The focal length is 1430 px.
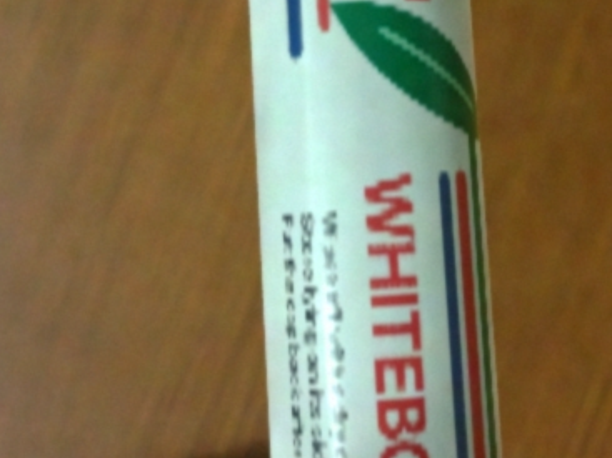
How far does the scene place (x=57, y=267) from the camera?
0.21m

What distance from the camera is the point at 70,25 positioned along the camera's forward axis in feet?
0.70

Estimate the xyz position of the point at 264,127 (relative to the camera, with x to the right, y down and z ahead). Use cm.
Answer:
(-0.3, -0.7, 9.6)

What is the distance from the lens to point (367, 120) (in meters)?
0.09

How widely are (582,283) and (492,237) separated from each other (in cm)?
1.5

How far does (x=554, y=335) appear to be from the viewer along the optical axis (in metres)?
0.21

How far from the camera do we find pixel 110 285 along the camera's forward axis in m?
0.21

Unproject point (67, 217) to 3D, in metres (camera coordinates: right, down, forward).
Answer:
(-0.035, -0.002, 0.214)

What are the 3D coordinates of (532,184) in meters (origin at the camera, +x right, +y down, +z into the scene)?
(0.033, -0.007, 0.207)

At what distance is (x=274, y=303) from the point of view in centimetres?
9.6

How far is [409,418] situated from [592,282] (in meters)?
0.12

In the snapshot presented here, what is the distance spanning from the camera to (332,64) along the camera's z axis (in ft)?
0.30

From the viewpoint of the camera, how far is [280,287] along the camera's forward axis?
0.312 ft

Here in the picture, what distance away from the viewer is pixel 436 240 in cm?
9.3
